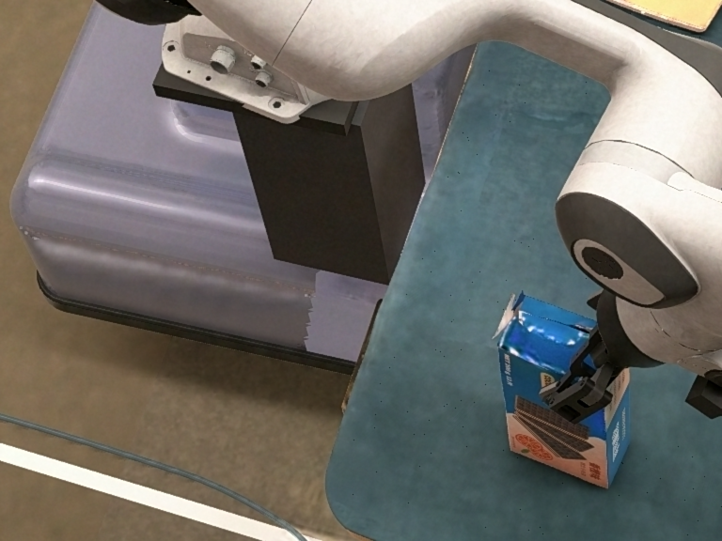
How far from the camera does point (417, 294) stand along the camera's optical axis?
1.894m

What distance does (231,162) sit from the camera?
241.0 cm

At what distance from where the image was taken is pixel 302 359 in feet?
8.232

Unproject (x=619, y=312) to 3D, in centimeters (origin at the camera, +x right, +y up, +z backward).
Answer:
(18.8, -3.0, -146.8)

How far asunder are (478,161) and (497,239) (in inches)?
3.57

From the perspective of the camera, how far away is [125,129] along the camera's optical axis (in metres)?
2.449

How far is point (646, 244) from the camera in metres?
1.336

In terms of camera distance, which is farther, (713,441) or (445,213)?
(445,213)

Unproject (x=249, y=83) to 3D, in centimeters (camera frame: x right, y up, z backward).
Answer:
(-11.1, 18.6, -200.3)

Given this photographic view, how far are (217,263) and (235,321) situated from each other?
0.137 metres

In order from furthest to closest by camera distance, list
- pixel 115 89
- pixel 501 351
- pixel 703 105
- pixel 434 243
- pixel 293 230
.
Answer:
1. pixel 115 89
2. pixel 293 230
3. pixel 434 243
4. pixel 501 351
5. pixel 703 105

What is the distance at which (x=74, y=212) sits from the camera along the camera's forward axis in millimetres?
2395

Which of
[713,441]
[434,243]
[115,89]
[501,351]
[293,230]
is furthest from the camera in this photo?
[115,89]

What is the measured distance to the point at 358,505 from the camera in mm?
1796

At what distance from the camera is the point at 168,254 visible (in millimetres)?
2384

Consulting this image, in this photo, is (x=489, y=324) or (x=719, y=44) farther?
(x=719, y=44)

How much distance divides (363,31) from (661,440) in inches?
24.78

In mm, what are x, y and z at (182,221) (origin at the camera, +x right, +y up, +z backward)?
(-208, 58, -2360)

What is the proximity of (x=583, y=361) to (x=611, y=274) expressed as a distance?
23.8 centimetres

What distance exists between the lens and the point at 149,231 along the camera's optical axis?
2.376 meters

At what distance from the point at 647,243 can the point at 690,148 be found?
0.242 feet

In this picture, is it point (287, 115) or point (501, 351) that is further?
point (287, 115)

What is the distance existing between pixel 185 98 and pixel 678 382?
0.573m
